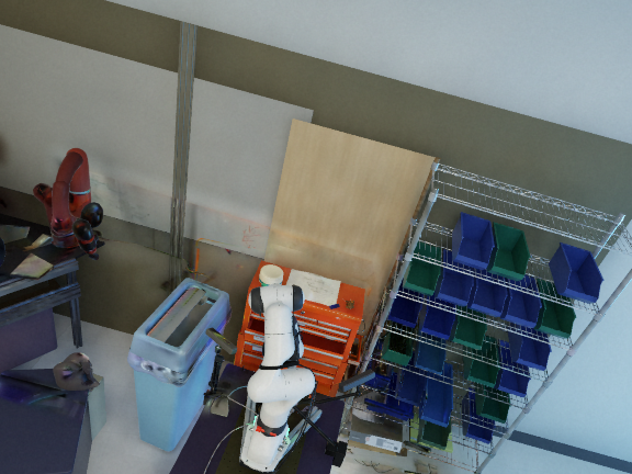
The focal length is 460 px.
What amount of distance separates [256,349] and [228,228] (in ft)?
2.293

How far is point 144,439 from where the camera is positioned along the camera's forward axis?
259.0cm

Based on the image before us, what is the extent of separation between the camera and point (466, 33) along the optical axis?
1890 millimetres

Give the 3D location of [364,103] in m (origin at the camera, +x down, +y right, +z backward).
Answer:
(-0.609, 0.224, -2.108)

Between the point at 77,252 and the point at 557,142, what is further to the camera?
the point at 77,252

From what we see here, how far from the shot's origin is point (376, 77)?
2.038m

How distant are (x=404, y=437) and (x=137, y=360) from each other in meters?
1.767

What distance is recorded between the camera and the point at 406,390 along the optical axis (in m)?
2.591

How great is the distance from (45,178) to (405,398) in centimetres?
233.2

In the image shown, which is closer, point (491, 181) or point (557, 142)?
point (557, 142)

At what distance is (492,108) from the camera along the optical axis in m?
2.024

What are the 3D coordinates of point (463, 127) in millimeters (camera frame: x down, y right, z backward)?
(-496, 672, -2090)

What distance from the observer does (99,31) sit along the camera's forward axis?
213.9 cm

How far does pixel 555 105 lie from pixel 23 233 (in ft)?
9.393

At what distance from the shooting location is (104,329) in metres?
3.190

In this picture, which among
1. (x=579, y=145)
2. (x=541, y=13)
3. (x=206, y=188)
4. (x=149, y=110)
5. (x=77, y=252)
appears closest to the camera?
(x=541, y=13)

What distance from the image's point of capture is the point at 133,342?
2165 mm
